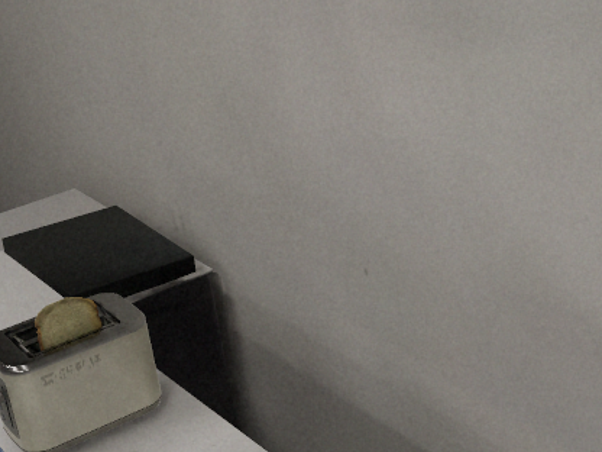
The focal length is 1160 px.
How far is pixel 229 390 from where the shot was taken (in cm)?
299.0

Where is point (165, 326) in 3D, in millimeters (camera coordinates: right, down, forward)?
(-323, 242, 2826)

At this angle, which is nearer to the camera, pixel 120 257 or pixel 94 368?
pixel 94 368

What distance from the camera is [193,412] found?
6.586 ft

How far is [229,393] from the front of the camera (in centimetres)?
299.3

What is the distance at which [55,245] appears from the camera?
2967 millimetres

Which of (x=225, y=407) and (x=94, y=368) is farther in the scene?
(x=225, y=407)

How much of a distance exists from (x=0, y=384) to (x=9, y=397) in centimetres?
2.7

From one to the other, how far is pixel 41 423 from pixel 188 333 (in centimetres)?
98.5

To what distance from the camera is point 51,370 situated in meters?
1.88

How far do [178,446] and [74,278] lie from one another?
3.140 ft

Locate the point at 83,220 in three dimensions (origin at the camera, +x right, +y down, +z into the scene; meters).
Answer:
(-0.567, -0.013, 3.096)

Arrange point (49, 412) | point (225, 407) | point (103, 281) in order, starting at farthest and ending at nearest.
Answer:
1. point (225, 407)
2. point (103, 281)
3. point (49, 412)

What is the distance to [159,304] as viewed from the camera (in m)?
2.80

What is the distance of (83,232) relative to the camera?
3027mm

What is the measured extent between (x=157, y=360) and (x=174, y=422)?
86.3 centimetres

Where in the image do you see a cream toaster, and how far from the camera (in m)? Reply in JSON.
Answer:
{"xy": [34, 400], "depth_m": 1.879}

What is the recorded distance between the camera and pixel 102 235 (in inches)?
118.15
